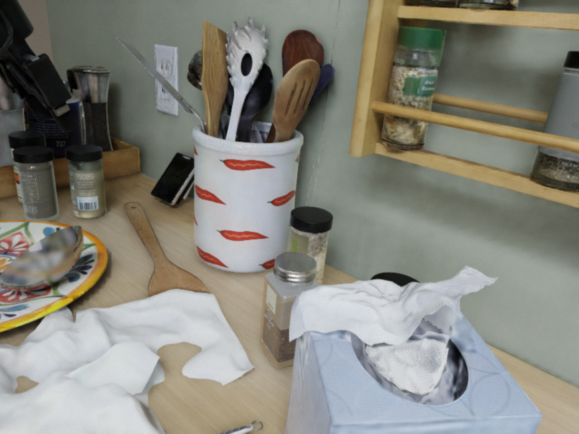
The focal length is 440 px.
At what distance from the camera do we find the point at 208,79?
0.572 metres

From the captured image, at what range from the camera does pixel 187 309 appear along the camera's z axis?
18.82 inches

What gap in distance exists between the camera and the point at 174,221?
2.346ft

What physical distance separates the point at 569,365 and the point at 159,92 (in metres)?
0.737

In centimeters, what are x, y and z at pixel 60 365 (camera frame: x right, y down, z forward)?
(-20.3, 13.2, 39.8)

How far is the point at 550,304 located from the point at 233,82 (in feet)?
1.551

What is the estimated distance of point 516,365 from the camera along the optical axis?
0.460 m

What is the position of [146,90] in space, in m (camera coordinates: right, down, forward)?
(-0.270, -0.239, 0.841)

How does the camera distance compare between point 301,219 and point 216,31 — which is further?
point 216,31

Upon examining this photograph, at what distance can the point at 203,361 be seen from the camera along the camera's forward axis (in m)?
0.420

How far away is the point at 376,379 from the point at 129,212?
0.556 meters

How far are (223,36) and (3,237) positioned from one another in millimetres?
397

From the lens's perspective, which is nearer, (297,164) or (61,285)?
(61,285)

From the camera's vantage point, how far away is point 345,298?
0.289 meters

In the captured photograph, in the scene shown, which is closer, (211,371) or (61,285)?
(211,371)

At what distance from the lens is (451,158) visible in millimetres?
424

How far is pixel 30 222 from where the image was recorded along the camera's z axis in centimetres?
62.9
